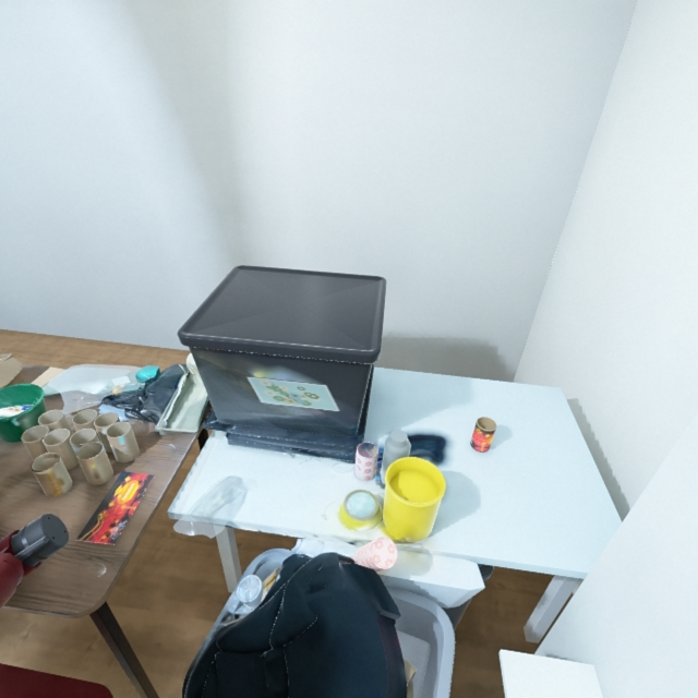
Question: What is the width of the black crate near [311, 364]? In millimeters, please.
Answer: Approximately 490 mm.

